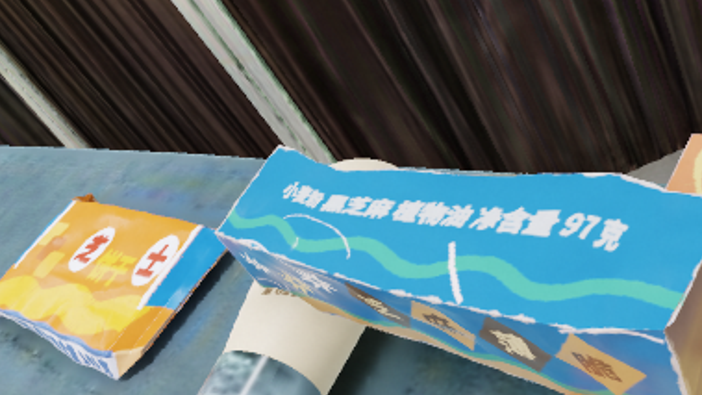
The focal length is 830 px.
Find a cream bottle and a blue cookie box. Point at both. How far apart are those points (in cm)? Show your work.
Cream bottle: pixel (300, 332), depth ≈ 34.7 cm
Blue cookie box: pixel (489, 267), depth ≈ 25.4 cm
Gap across the image ≈ 8.0 cm
Depth gap = 34.7 - 25.4 = 9.3 cm
Total distance = sqrt(gap across the image^2 + depth gap^2) = sqrt(8.0^2 + 9.3^2) = 12.3 cm
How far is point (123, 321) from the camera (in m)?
0.449
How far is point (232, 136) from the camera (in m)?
1.019
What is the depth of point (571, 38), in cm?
93.7
